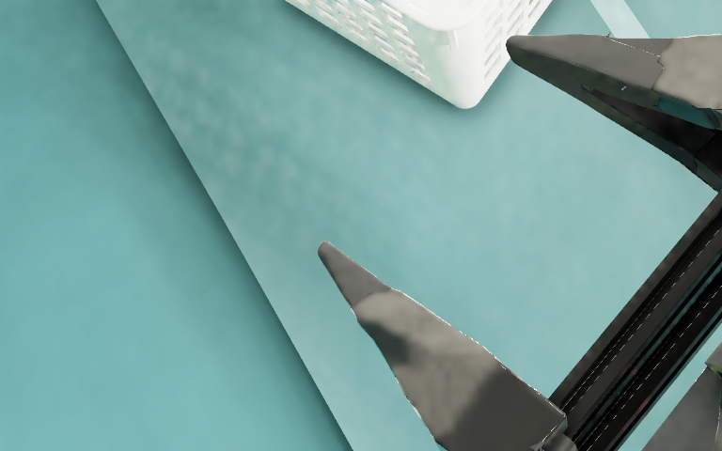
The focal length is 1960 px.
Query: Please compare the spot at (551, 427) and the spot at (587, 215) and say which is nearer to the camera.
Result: The spot at (551, 427) is the nearer one.
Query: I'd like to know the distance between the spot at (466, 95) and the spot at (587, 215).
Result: Around 6.9 centimeters, point to point.
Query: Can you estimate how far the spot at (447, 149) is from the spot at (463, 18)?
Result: Straight line: 12.6 centimeters.
